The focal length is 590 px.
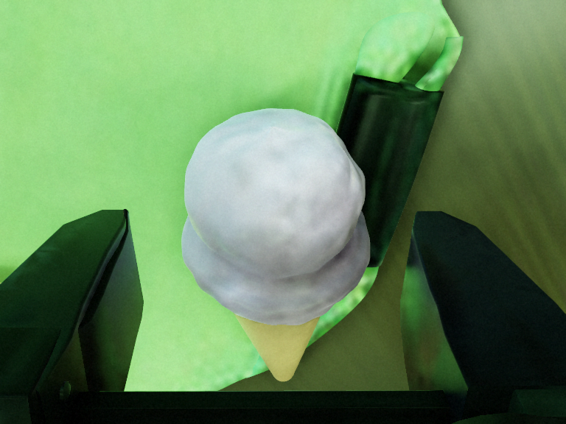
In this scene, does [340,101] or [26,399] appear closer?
[26,399]

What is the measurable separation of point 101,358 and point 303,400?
3.2 centimetres

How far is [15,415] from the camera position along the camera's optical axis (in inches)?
2.77

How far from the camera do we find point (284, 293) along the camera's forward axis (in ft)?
0.373

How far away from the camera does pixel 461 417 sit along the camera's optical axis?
0.250ft

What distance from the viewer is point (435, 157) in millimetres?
144

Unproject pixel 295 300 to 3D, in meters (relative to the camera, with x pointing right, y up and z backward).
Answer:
(0.002, -0.017, -0.114)

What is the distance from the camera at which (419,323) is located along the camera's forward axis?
0.320 feet

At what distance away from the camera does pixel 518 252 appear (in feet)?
0.516

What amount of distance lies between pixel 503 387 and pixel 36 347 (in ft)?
0.196

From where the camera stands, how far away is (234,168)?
102 millimetres

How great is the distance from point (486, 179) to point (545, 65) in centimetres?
3.0

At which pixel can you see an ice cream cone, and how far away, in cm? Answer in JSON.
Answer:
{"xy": [259, 214], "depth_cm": 10.1}

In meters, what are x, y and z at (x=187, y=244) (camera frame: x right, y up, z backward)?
(-0.020, -0.007, -0.123)

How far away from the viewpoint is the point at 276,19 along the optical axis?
125 millimetres

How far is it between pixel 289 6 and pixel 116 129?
48 millimetres

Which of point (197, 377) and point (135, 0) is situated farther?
point (197, 377)
